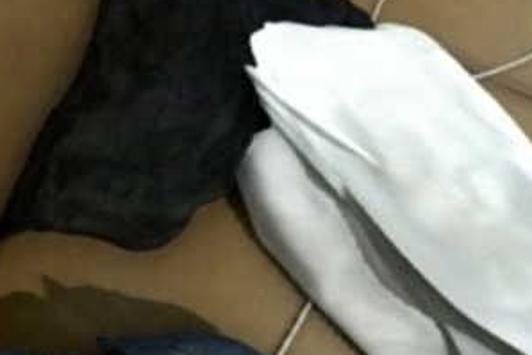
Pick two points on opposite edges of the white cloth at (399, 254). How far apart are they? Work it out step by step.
Actual size ≈ 18.7 cm
Edge pixels: (332, 319), (524, 134)
Apparent size = √((524 - 332)² + (319 - 134)²) = 267 px
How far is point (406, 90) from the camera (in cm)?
32.9
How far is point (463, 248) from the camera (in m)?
0.231
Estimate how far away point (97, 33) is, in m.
0.301
